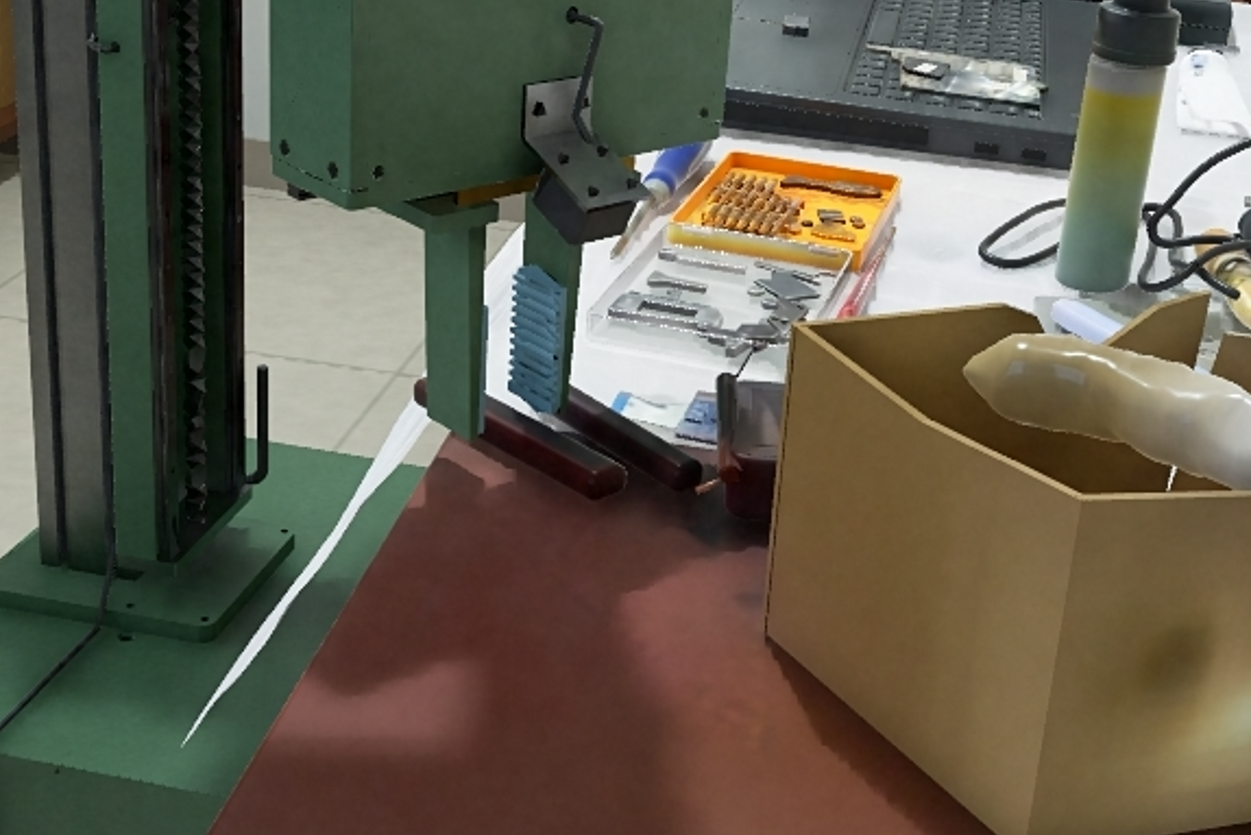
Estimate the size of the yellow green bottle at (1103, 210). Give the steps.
Physical size ≈ 10.4 cm
Endpoints: (1090, 294), (1128, 65)
Apparent size = √((1128 - 1090)² + (294 - 65)²) = 232 px
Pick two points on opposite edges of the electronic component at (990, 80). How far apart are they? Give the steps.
Physical size ≈ 8.4 cm
Endpoints: (900, 68), (1048, 89)
Apparent size = √((1048 - 900)² + (89 - 68)²) = 149 px
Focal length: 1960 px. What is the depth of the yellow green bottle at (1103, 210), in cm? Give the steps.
Depth = focal length × physical size / apparent size = 1960 × 10.4 / 232 = 87.9 cm
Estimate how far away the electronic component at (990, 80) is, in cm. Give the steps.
Depth = focal length × physical size / apparent size = 1960 × 8.4 / 149 = 110.5 cm
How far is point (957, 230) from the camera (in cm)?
94.2
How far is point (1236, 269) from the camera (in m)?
0.87
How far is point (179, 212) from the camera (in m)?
1.48
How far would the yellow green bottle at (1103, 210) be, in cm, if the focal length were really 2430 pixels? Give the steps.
Depth = focal length × physical size / apparent size = 2430 × 10.4 / 232 = 108.9 cm
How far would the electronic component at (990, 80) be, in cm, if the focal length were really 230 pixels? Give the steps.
Depth = focal length × physical size / apparent size = 230 × 8.4 / 149 = 13.0 cm
